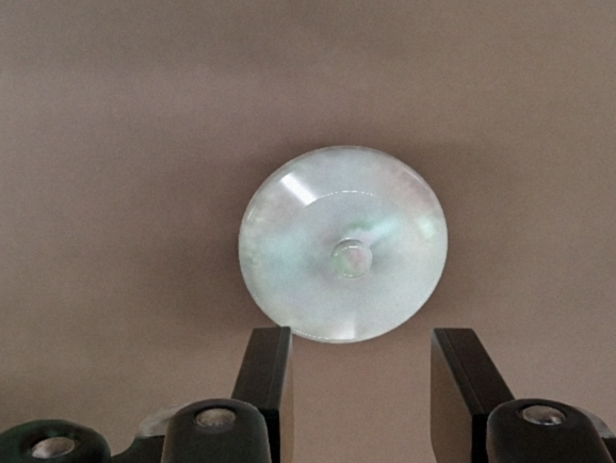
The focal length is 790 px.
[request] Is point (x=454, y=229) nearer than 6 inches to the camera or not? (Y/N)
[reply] N.
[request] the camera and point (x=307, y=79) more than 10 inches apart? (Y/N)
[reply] N.
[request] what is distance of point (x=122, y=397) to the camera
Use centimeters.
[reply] 23.8 centimeters.
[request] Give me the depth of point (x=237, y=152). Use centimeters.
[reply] 22.0 centimeters.
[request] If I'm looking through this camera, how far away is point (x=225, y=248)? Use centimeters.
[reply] 22.7 centimeters.
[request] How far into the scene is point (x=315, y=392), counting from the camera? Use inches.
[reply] 9.4 inches.
